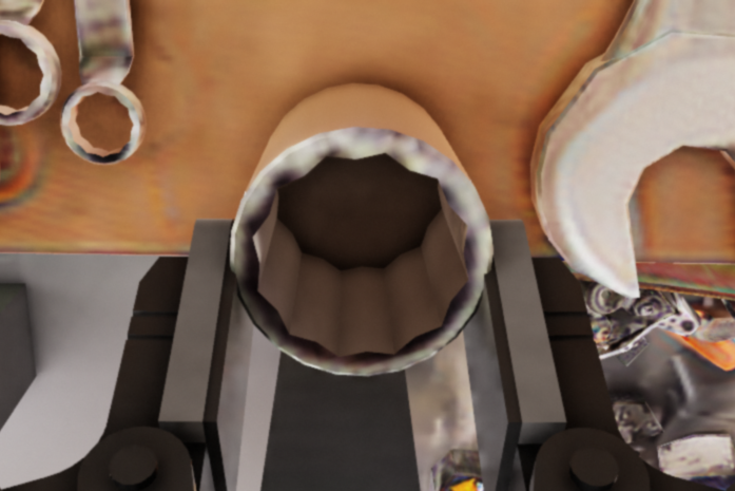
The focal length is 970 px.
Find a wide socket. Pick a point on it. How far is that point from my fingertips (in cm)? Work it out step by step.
Where the fingertips would meet: pixel (358, 294), depth ≈ 13.9 cm
Wide socket: pixel (399, 226), depth ≈ 15.8 cm
Forward = object depth - fingertip depth = 15.8 - 13.9 = 1.9 cm
Right of the fingertips ≈ 0.7 cm
Down from the fingertips ≈ -1.0 cm
Distance = √(forward² + right² + down²) = √(1.9² + 0.7² + (-1.0)²) = 2.3 cm
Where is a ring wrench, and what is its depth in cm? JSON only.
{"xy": [17, 24], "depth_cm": 14.3}
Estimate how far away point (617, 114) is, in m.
0.153
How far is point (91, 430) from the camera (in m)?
1.397
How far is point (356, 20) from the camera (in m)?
0.156
